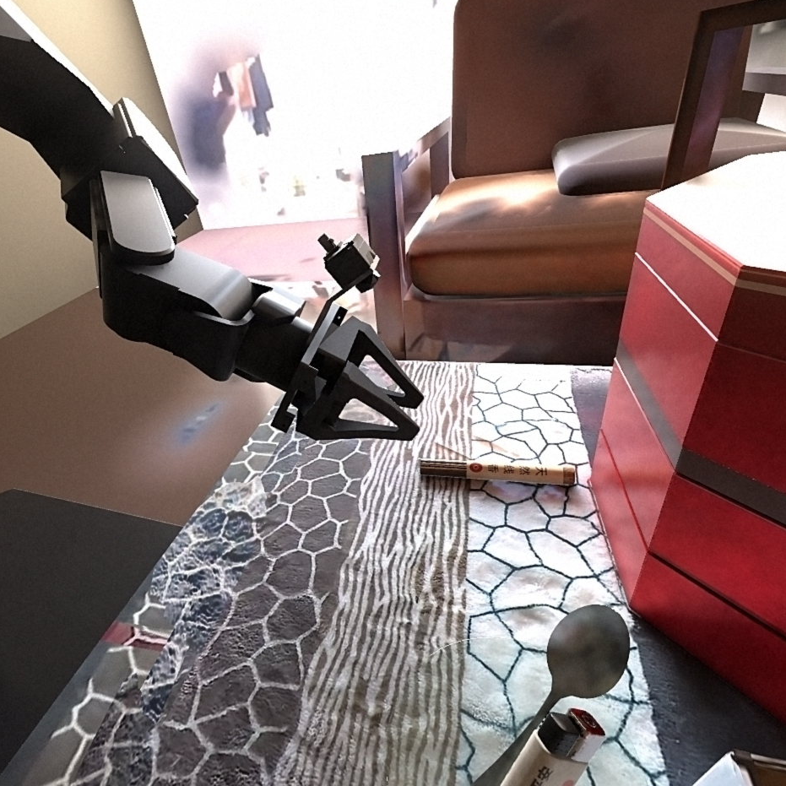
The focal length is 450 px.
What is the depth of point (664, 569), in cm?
24.1
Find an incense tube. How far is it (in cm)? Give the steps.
Location: (455, 468)
Edges: (417, 465), (569, 475)
Span in pixels = sqrt((569 - 417)^2 + (475 - 465)^2) = 152 px
True span ≈ 11.7 cm
Depth = focal length * true span / span in pixels = 450 * 11.7 / 152 = 34.6 cm
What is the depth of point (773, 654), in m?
0.209
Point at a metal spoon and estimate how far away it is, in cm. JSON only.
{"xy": [577, 669], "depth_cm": 18.6}
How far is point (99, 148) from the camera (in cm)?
42.4
